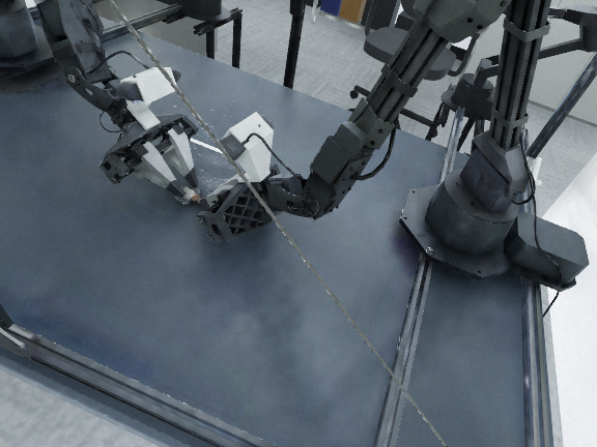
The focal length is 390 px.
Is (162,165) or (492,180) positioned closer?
(492,180)

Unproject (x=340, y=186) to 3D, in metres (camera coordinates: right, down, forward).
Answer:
(0.050, -0.043, 0.446)

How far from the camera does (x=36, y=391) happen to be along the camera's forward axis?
110.2 centimetres

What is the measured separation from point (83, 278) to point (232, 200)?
0.209 m

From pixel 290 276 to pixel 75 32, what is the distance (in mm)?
442

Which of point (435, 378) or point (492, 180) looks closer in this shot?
point (435, 378)

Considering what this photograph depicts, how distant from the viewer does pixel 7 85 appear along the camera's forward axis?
77.8 cm

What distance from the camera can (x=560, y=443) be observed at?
3.851ft

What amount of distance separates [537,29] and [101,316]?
57.5 centimetres

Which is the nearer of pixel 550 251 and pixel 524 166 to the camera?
pixel 524 166

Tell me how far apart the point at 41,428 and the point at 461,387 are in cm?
106.8

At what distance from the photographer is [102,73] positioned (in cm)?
58.7

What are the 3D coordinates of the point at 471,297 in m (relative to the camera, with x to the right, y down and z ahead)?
(0.273, 0.117, 0.586)

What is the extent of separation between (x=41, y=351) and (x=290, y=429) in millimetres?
275

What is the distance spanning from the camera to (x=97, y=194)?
0.621 metres

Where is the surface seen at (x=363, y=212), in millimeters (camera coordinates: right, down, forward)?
(118, -20, 686)

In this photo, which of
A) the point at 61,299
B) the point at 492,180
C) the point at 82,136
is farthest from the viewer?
the point at 82,136

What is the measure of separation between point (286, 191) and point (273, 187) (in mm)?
21

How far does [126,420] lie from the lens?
16.16 inches

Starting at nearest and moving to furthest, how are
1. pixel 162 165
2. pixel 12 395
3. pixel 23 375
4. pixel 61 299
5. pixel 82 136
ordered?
pixel 23 375
pixel 61 299
pixel 162 165
pixel 82 136
pixel 12 395

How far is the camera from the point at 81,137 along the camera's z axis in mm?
708

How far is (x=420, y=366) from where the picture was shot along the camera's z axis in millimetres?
493

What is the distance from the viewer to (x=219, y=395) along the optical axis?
43.8cm
